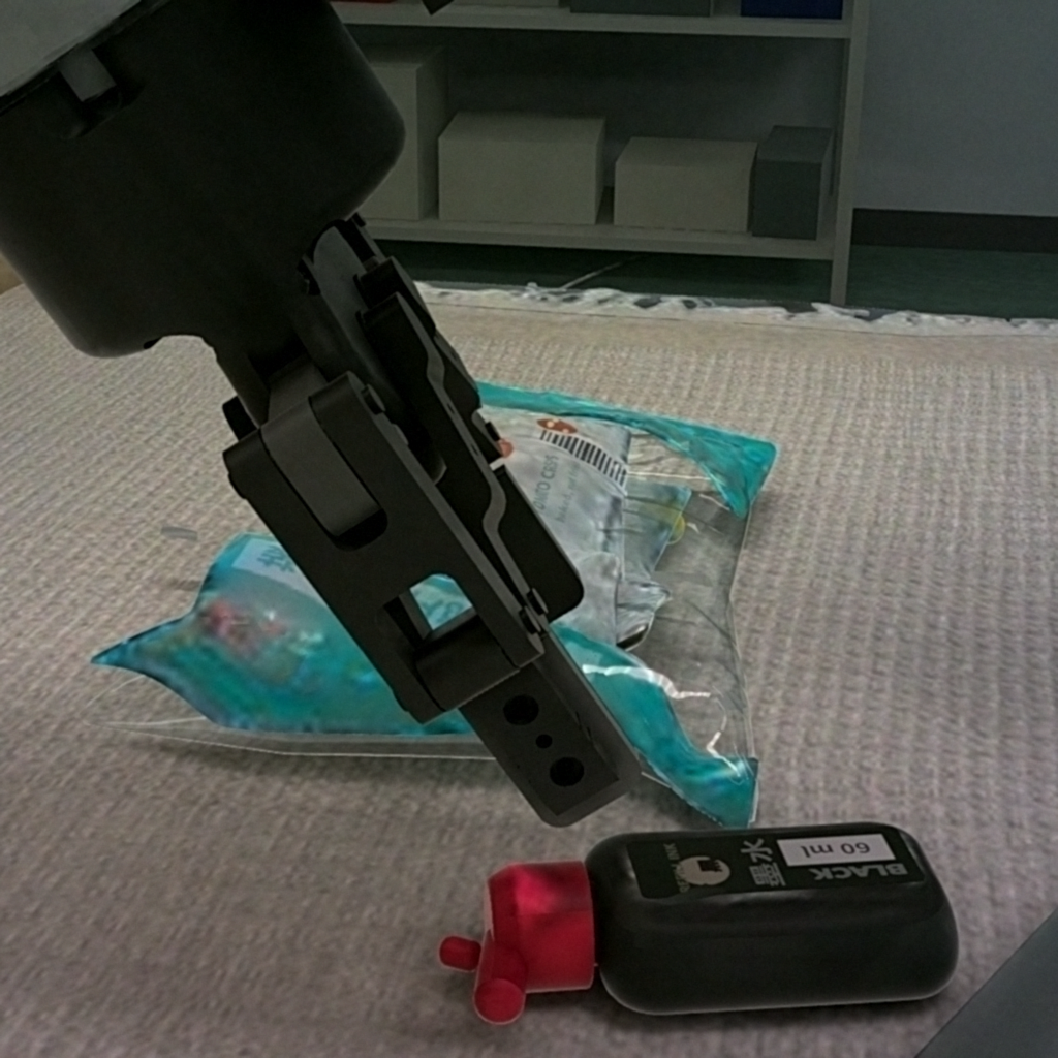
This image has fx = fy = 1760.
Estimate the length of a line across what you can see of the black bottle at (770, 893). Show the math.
True span ~ 4.3 cm
Endpoints: (766, 827), (777, 1007)
Apparent span = sqrt((777 - 766)**2 + (1007 - 827)**2) = 180 px
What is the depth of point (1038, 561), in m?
0.621
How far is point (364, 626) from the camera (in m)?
0.288
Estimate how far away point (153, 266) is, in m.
0.293
